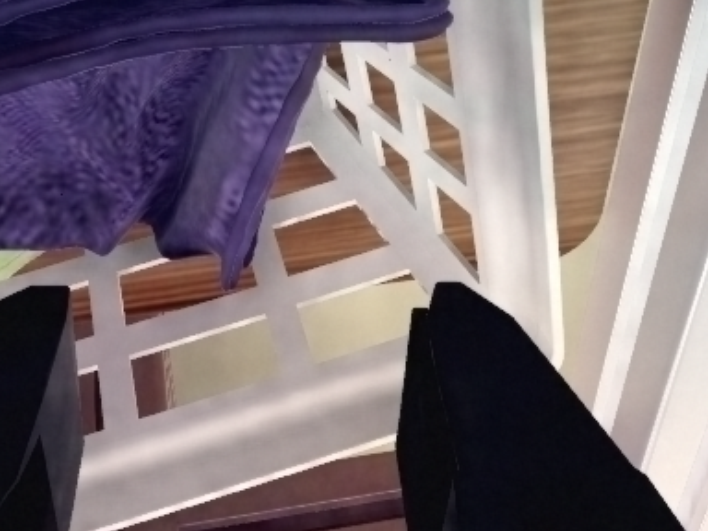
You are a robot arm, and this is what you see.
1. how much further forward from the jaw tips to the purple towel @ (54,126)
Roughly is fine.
roughly 5 cm
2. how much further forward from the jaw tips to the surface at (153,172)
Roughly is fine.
roughly 6 cm
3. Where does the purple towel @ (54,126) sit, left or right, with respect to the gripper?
left
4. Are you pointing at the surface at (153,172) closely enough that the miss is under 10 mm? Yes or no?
no
